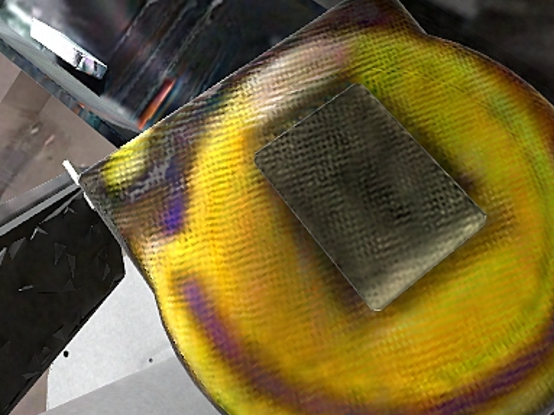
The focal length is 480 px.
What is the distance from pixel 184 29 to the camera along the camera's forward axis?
15.7cm

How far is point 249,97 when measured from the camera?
76mm

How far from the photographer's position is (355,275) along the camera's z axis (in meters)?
0.061

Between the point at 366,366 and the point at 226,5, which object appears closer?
the point at 366,366

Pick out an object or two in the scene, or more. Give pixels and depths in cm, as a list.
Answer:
- white scrap (73,55): 15.6 cm

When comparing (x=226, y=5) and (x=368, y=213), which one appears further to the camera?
(x=226, y=5)

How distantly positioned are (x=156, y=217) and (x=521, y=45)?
0.071 meters

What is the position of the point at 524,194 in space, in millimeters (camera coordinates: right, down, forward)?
(35, -2, 64)

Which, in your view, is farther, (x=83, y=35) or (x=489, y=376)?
(x=83, y=35)

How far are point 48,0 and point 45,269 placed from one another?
0.139 metres

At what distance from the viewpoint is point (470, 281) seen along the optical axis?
0.062m

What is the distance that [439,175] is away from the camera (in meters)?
0.063

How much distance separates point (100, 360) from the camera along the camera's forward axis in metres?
0.793

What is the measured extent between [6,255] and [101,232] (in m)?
0.026

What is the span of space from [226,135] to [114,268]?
0.126 feet

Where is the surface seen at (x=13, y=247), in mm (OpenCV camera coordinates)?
(-35, 5, 68)

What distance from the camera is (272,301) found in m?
0.065

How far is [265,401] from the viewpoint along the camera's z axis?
0.062 metres
